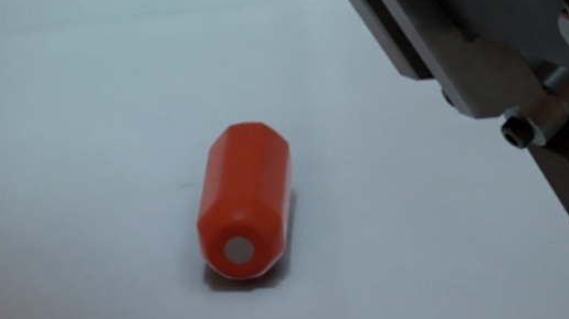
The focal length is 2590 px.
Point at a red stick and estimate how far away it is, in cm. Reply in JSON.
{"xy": [250, 178], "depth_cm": 53.3}
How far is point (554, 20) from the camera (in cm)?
38.1
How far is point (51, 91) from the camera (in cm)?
63.8
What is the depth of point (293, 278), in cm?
52.8
